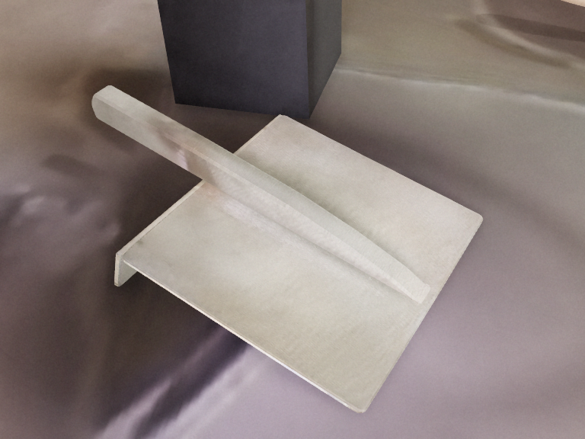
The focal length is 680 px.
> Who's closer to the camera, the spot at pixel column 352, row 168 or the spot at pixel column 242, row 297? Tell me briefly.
The spot at pixel column 242, row 297.
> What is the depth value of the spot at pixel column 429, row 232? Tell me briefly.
Looks like 500 mm.
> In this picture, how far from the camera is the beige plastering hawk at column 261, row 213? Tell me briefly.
It's roughly 491 mm from the lens.
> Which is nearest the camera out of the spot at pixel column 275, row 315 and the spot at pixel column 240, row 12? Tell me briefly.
I'd say the spot at pixel column 275, row 315.
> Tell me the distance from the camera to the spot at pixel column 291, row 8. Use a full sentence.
The camera is 566 mm from the spot at pixel column 291, row 8.
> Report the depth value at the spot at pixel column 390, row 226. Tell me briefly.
About 499 mm.
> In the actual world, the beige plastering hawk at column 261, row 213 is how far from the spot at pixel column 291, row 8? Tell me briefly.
Roughly 189 mm.
